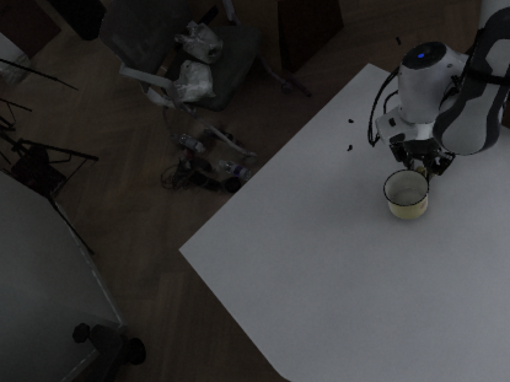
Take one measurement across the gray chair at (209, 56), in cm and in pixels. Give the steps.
Actual size ≈ 60.2 cm
Endpoints: (151, 101), (250, 26)
Apparent size = √((250 - 151)² + (101 - 26)²) = 124 px
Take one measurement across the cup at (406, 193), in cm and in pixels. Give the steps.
Actual size ≈ 11.8 cm
Endpoints: (402, 169), (412, 218)
Apparent size = √((412 - 402)² + (218 - 169)²) = 50 px
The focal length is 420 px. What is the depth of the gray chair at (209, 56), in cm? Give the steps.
Distance = focal length × actual size / apparent size = 420 × 60.2 / 124 = 203.9 cm
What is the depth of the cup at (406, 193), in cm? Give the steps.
Distance = focal length × actual size / apparent size = 420 × 11.8 / 50 = 99.1 cm
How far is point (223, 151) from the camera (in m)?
2.305
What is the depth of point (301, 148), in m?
1.213
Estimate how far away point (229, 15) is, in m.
2.028
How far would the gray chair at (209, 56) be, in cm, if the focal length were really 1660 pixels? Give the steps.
Distance = focal length × actual size / apparent size = 1660 × 60.2 / 124 = 805.9 cm
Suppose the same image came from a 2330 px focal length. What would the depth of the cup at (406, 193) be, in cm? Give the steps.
Distance = focal length × actual size / apparent size = 2330 × 11.8 / 50 = 549.9 cm
